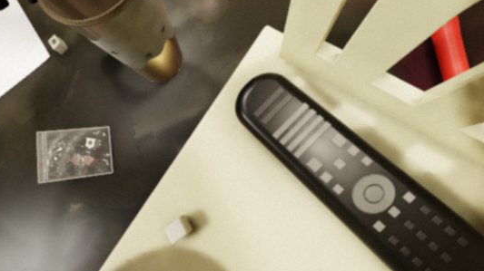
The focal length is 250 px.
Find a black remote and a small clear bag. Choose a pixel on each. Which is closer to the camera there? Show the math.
Black remote: pixel (281, 115), depth: about 19.2 cm
Small clear bag: pixel (70, 152), depth: about 32.7 cm
Comparison: 19.2 < 32.7
Answer: black remote
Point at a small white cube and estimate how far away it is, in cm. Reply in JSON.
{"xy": [174, 229], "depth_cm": 20.0}
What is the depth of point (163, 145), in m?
0.33
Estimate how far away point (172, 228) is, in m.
0.20
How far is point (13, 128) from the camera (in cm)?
37.0
